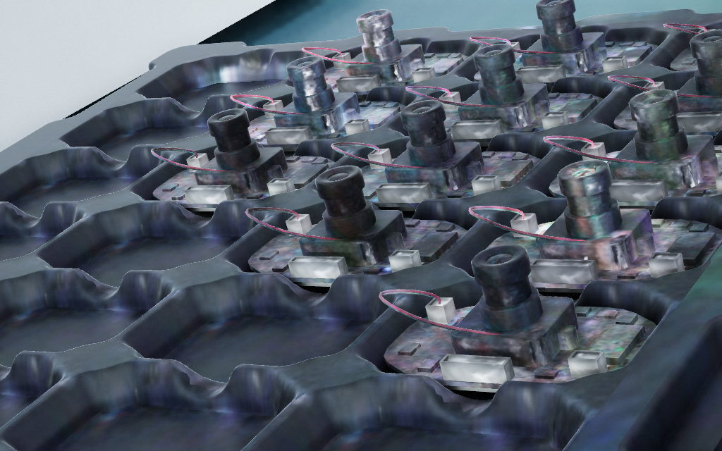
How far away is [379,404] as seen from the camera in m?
0.40

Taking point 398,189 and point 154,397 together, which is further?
point 398,189

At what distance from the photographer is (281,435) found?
0.39 meters

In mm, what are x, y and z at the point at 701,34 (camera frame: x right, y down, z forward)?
(107, -60, 519)

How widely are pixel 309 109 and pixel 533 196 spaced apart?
0.14 m

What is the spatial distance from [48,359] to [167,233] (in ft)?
0.34

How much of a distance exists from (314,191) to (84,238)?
3.27 inches

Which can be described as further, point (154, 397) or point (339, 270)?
point (339, 270)

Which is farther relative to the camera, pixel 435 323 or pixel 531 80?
pixel 531 80

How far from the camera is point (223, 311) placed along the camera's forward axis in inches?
18.90

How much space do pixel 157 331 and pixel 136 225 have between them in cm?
10.0

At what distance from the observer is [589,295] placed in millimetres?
419

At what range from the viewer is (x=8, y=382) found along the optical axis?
0.47 m

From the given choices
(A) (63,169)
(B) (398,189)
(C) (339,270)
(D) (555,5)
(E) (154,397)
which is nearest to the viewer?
(E) (154,397)

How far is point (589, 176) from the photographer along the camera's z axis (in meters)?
0.43

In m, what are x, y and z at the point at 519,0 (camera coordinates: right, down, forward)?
(0.078, -0.111, 0.812)

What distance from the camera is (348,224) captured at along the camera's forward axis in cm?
47.8

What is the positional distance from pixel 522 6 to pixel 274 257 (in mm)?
340

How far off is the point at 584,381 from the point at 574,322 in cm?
3.3

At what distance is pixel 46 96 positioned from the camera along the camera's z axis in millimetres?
718

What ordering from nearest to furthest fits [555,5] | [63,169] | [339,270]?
[339,270] → [555,5] → [63,169]

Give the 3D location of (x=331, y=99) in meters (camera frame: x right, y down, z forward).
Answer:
(-0.011, -0.046, 0.601)

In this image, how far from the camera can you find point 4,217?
597 millimetres
